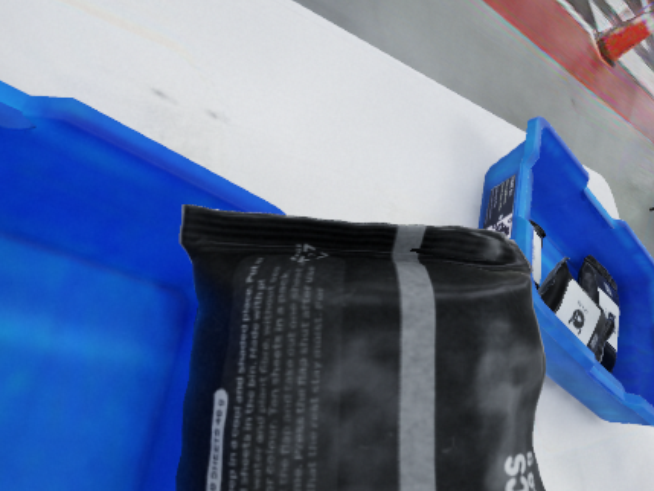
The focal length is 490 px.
If you measured straight from the spot at x=566, y=157 to the spot at x=220, y=246 with a ruler, what would you get? Use a full sentence.
=> The direct distance between the spot at x=566, y=157 and the spot at x=220, y=246 works out to 509 mm.
For this image, determine the depth of the spot at x=327, y=266. Use a full sentence.
=> In this image, the depth of the spot at x=327, y=266 is roughly 104 mm.
Looking at this photo, would you say the spot at x=220, y=246 is nearer to the camera than the spot at x=38, y=282? Answer yes or no.
=> Yes
What is the distance between the camera and the spot at x=284, y=270? Use a full sentence.
=> The z-distance from the camera to the spot at x=284, y=270 is 103 mm.
Tell me the distance from the viewpoint to the spot at x=523, y=305. Use a full sentence.
=> The camera's distance to the spot at x=523, y=305 comes out to 101 mm.
How far are the spot at x=284, y=270 and the spot at x=38, y=282 from each other? Use a full sentence.
=> A straight line from the spot at x=284, y=270 to the spot at x=38, y=282 would be 178 mm long.
Need the farther of the spot at x=191, y=48 and the spot at x=566, y=157 from the camera. Use a full sentence.
=> Of the spot at x=191, y=48 and the spot at x=566, y=157, the one with the larger depth is the spot at x=566, y=157.
